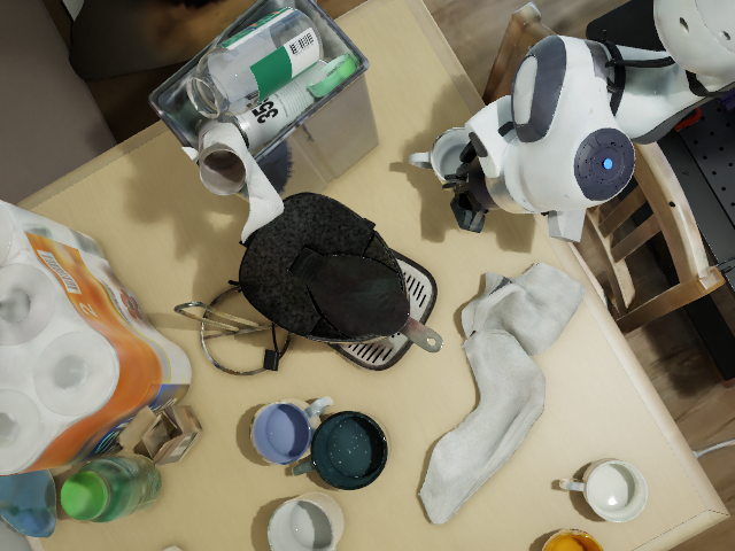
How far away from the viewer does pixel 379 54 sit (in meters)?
1.47

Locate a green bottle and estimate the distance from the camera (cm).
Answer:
(129,488), 130.5 cm

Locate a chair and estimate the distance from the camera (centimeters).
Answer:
(672,226), 131.0 centimeters

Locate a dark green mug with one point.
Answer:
(333, 451)

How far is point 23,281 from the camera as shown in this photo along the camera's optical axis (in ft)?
3.88

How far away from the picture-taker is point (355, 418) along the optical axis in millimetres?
1407

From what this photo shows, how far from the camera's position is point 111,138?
1.83m

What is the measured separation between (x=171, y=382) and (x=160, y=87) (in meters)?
0.43

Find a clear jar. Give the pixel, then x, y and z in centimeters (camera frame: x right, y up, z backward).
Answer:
[227, 82], at (-15.1, 21.0, -106.3)

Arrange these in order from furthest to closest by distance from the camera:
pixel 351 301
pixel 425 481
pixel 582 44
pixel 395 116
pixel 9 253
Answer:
1. pixel 395 116
2. pixel 425 481
3. pixel 9 253
4. pixel 351 301
5. pixel 582 44

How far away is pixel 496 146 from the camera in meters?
1.07

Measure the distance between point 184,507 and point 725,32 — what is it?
3.307 ft

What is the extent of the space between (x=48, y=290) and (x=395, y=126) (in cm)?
56.1

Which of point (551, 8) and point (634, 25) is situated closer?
point (634, 25)

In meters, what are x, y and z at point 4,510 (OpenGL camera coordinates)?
(-0.500, -0.323, -1.350)

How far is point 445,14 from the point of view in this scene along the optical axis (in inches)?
89.36

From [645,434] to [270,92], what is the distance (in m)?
0.70

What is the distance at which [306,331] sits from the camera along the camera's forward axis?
111.6cm

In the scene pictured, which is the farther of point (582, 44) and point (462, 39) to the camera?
point (462, 39)

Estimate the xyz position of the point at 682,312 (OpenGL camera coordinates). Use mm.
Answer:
(684, -81, -2128)

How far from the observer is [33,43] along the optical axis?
70.38 inches

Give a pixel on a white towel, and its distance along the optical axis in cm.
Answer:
[526,307], 132.8 cm
